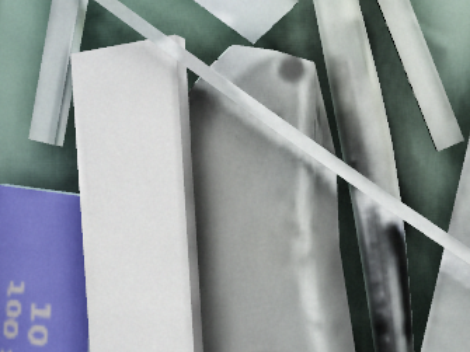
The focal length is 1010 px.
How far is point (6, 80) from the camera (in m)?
0.226
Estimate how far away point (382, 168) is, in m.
0.219
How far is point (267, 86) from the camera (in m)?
0.214
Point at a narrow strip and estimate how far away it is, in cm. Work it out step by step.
Location: (345, 13)
Endpoints: (331, 94), (379, 85)
Apparent span = √((379 - 331)² + (94 - 85)²) = 49 px
True span ≈ 1.1 cm
Depth = focal length · true span / apparent span = 1010 · 1.1 / 49 = 22.7 cm
